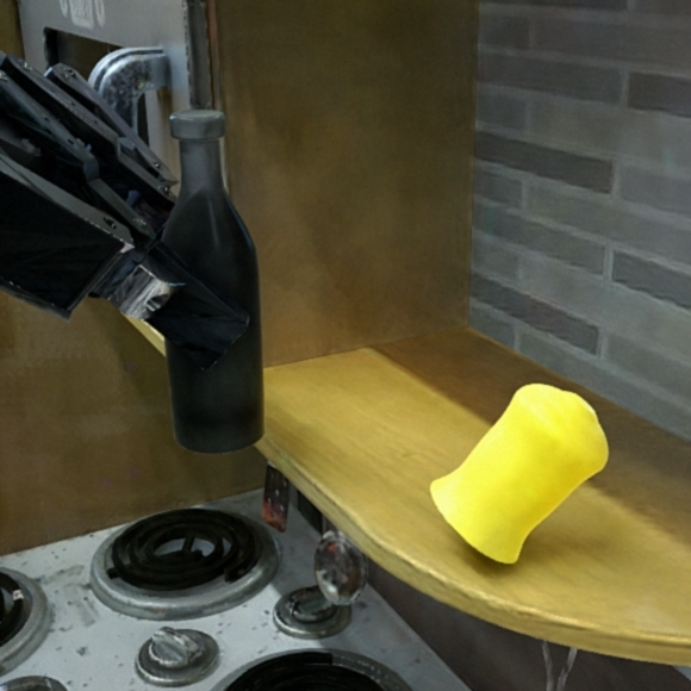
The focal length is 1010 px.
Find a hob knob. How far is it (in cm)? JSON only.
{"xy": [307, 601], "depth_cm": 67.3}
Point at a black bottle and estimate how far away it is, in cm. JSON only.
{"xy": [200, 235], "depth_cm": 30.9}
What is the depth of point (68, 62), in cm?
57.8
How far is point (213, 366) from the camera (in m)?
0.323
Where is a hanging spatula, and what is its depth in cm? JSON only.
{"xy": [269, 483], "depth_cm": 68.2}
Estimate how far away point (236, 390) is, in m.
0.329
